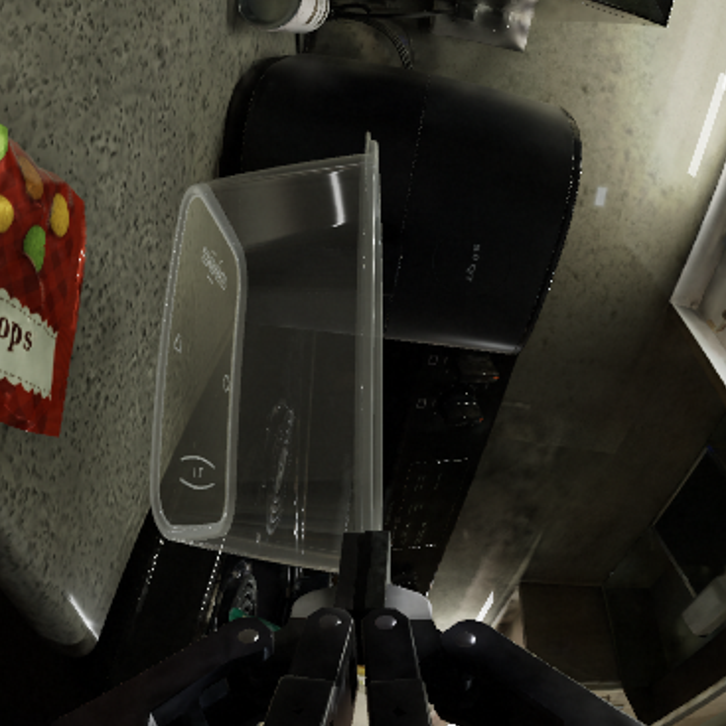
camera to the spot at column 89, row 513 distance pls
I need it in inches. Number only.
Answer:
10.5
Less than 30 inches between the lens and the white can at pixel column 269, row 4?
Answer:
Yes.
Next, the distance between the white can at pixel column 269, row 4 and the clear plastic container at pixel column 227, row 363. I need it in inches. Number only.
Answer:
12.4
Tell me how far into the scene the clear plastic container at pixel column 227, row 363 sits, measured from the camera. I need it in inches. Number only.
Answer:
7.3
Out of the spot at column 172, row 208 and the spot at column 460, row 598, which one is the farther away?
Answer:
spot at column 460, row 598
